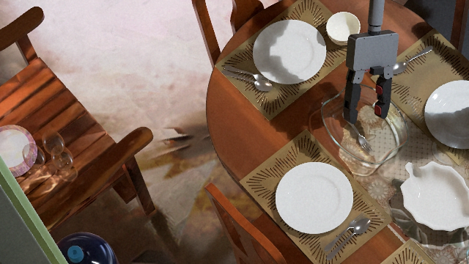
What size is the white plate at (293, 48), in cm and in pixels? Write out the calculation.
True size: about 26.0 cm
Edges: (253, 52), (326, 52)
Size in the image = 326 - 253 = 73 px
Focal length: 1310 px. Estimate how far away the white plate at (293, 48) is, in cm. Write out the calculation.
Distance = focal length * true size / size in the image = 1310 * 26.0 / 73 = 466.6 cm
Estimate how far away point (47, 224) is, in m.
4.70
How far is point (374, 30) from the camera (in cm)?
425.9
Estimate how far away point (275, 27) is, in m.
4.71
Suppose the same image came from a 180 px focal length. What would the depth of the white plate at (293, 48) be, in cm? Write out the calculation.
Distance = focal length * true size / size in the image = 180 * 26.0 / 73 = 64.1 cm
